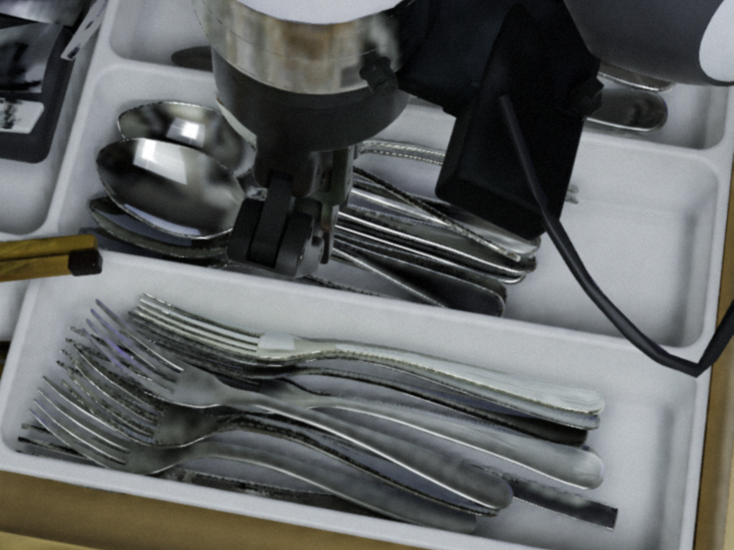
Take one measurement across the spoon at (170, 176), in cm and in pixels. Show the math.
Real size ≈ 3.8 cm
Opposite edges: (150, 224), (184, 146)
Size in the image = √((184 − 150)² + (224 − 146)²) = 85 px
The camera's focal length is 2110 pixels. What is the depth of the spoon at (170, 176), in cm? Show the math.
Depth = focal length × real size ÷ size in the image = 2110 × 3.8 ÷ 85 = 94.3 cm
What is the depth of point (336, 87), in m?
0.699
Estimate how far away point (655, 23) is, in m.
0.590
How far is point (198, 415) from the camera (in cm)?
86.7
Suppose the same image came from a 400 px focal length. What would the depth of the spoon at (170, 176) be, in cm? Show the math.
Depth = focal length × real size ÷ size in the image = 400 × 3.8 ÷ 85 = 17.9 cm
